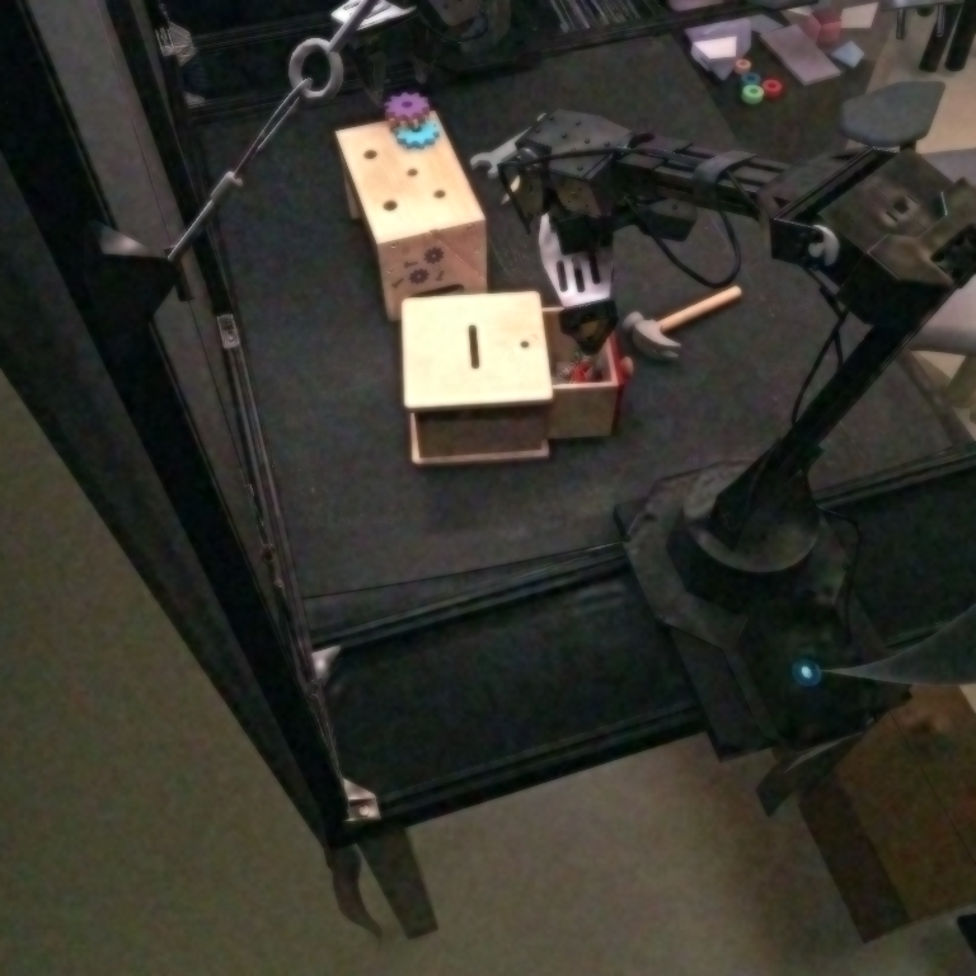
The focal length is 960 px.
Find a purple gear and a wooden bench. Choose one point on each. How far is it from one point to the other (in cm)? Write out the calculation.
Purple gear: at (420, 107), depth ~ 114.0 cm
Wooden bench: at (414, 202), depth ~ 109.1 cm
Difference in the image plane ~ 12.7 cm
Depth difference = 114.0 - 109.1 = 4.9 cm
Distance = sqrt(difference in the image plane**2 + depth difference**2) = sqrt(12.7**2 + 4.9**2) = 13.6 cm
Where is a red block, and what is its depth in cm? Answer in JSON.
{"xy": [821, 29], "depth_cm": 185.8}
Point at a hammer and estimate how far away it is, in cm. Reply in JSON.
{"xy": [661, 346], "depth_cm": 110.4}
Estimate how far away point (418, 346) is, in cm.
99.7
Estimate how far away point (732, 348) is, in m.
1.136
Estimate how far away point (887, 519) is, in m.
1.007
